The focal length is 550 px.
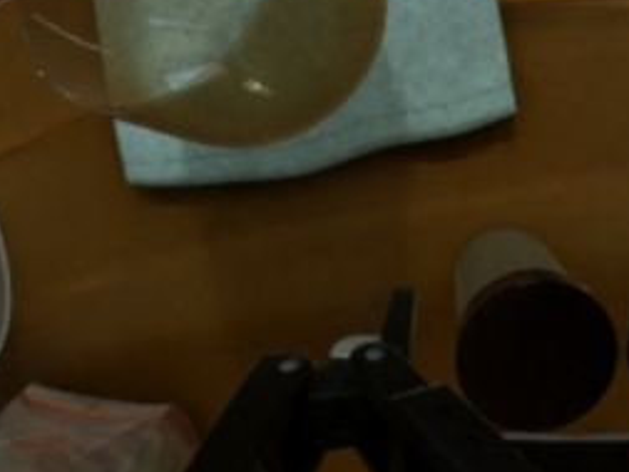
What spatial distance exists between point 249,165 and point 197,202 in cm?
3.4

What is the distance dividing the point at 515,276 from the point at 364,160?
0.100 metres

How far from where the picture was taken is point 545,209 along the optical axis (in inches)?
8.06

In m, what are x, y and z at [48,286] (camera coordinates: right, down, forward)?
(-0.141, 0.022, 0.266)

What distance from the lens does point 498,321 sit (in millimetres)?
129

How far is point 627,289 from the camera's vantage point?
20.1 cm

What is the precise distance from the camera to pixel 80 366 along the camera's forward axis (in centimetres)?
27.0

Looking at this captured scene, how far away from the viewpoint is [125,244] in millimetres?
250

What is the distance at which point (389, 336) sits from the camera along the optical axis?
0.425 feet

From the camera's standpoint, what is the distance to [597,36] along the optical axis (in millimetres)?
188

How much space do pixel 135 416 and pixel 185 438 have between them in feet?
0.094

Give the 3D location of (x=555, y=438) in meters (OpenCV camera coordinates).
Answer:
(0.044, 0.037, 0.088)

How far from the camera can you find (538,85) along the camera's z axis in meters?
0.197

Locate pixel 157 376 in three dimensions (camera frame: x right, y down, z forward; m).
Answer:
(-0.080, 0.067, 0.260)

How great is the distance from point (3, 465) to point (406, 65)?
0.222 m

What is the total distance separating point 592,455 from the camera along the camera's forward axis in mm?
81
